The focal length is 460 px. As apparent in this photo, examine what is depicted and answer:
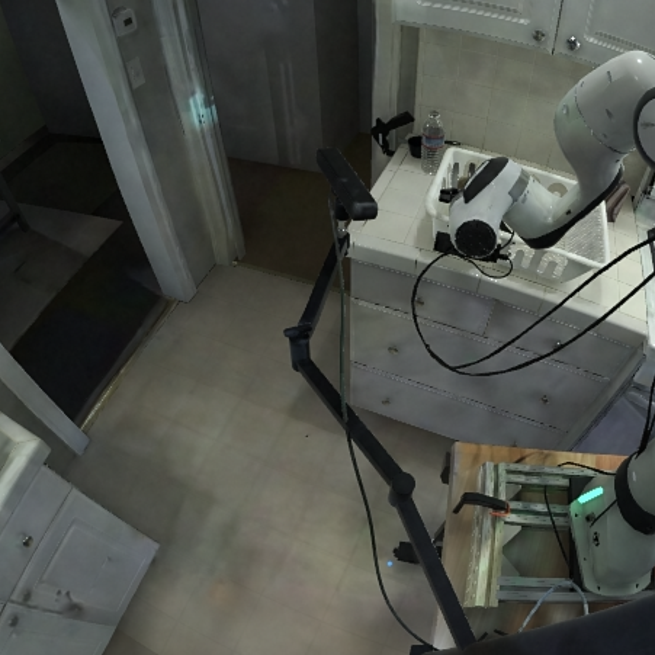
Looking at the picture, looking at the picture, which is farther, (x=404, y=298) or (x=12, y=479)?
(x=404, y=298)

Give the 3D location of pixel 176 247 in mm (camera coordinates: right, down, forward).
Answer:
(-694, -375, 2036)

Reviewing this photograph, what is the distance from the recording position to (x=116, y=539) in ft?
3.740

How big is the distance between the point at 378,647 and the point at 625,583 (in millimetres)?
1010

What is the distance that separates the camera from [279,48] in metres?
2.336

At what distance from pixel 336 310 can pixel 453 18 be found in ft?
4.855

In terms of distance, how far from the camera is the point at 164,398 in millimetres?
1912

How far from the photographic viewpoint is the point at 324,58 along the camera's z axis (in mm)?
2382

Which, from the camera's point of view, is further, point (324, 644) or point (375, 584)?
point (375, 584)

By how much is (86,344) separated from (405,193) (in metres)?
1.752

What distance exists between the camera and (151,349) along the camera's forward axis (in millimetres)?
2087

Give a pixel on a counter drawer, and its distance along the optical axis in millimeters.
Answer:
[442, 418], 1550 millimeters

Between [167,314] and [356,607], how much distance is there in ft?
5.256

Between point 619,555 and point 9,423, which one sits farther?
point 9,423

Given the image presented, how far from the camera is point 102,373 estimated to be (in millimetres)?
2008

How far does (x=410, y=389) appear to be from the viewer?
1497 millimetres

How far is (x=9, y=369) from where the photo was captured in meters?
1.289

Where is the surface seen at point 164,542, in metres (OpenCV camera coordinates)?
(-0.607, 0.794, 1.513)
